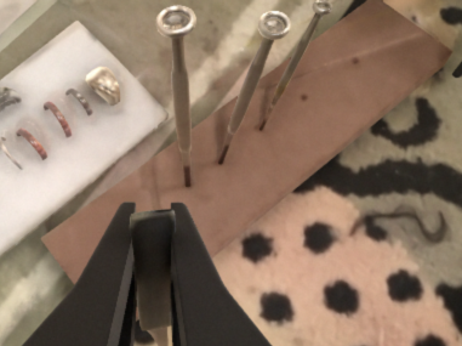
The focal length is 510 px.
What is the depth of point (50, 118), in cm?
27.4
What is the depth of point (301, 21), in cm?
31.5
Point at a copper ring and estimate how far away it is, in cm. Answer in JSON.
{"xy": [34, 145], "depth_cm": 25.7}
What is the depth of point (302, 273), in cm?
24.8
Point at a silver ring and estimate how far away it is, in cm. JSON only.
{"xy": [9, 92], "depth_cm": 26.5}
